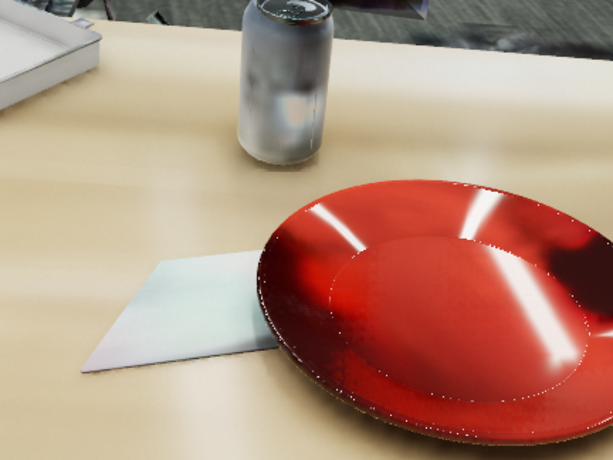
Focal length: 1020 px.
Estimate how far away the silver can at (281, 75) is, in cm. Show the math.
True size ≈ 6.5 cm
Opposite edges: (239, 74), (328, 78)
Size in the image = √((328 − 239)² + (78 − 74)²) = 89 px
Distance from the camera = focal length × true size ÷ size in the image = 1020 × 6.5 ÷ 89 = 74.5 cm
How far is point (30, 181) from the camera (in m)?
0.725
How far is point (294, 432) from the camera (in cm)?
55.8
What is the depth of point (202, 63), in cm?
90.3
